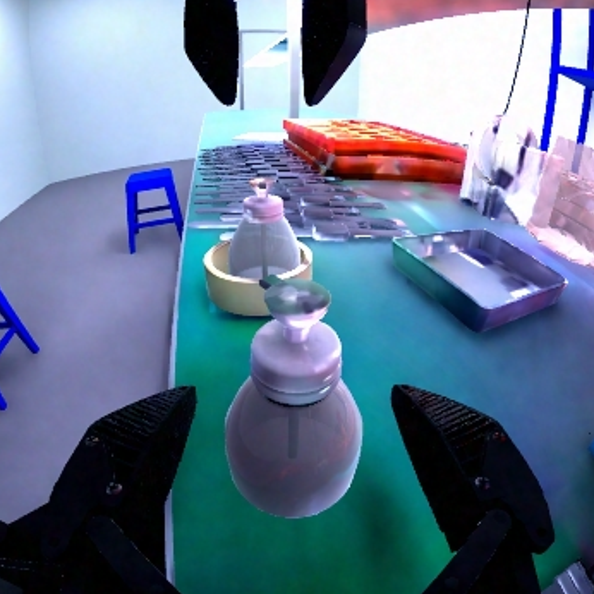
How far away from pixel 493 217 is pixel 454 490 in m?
0.566

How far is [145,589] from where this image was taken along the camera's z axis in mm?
52

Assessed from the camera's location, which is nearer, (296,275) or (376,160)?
(296,275)

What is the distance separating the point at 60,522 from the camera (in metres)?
0.064

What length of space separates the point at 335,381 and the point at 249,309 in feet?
0.552

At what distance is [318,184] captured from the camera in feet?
2.064

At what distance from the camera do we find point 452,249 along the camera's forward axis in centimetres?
40.7

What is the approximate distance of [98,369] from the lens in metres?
1.230

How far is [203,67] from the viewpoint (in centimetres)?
19.9

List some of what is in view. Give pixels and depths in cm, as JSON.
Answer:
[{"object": "translucent plastic bag", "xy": [589, 234], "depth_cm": 39.2}, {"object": "orange slatted rack", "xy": [339, 143], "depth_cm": 65.5}, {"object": "metal tray", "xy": [502, 272], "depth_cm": 37.3}]

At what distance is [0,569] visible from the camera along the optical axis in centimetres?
25.7

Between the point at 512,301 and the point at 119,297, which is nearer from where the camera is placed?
the point at 512,301

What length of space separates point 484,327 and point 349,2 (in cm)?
25.9

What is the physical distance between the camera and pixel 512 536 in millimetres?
68

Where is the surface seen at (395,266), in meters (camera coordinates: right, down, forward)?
(0.105, -0.033, 0.371)

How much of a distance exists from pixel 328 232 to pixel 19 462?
1.198 metres

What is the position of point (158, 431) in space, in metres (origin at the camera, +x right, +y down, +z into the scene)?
(-0.045, 0.044, 0.105)

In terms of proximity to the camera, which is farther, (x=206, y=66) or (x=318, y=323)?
(x=206, y=66)
